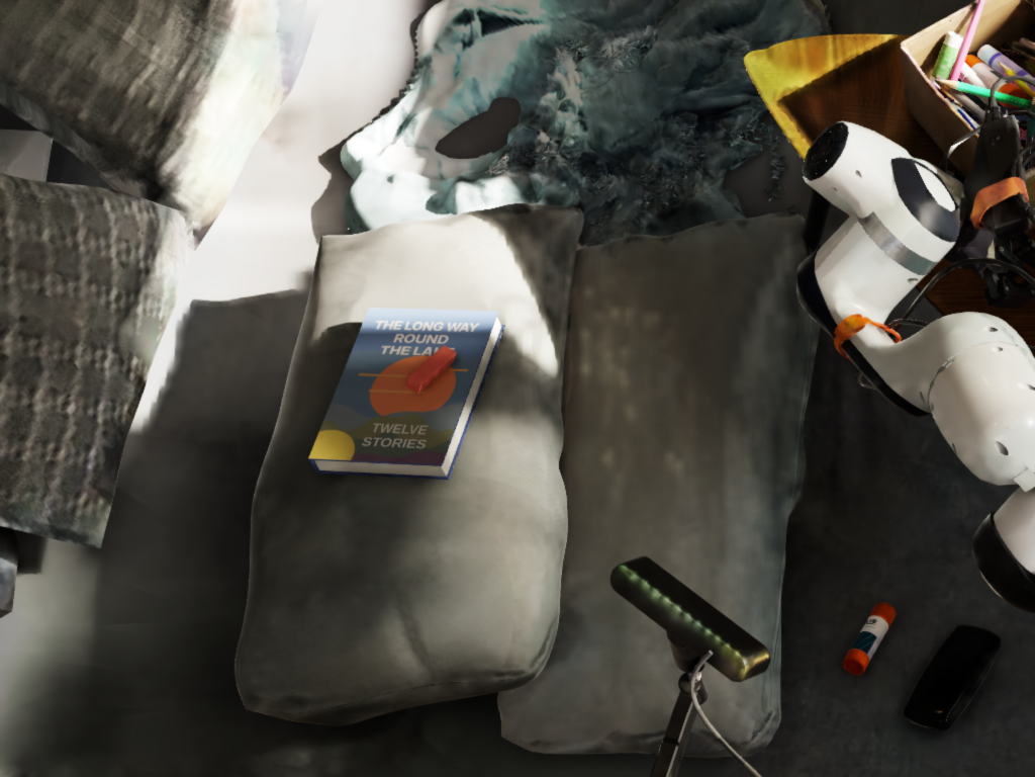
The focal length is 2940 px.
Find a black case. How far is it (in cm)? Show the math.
Location: (977, 653)
Opposite edges: (929, 663), (976, 692)
Apparent size = sqrt((976 - 929)**2 + (692 - 663)**2) = 55 px
Actual size ~ 6.6 cm
Depth = focal length * actual size / apparent size = 2940 * 6.6 / 55 = 352.8 cm
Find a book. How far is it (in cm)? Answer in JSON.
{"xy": [403, 436], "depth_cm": 349.2}
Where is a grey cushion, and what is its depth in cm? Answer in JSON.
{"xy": [389, 603], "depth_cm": 339.9}
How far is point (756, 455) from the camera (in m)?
3.521
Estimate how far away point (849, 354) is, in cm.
291.5
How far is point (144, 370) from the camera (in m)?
3.820
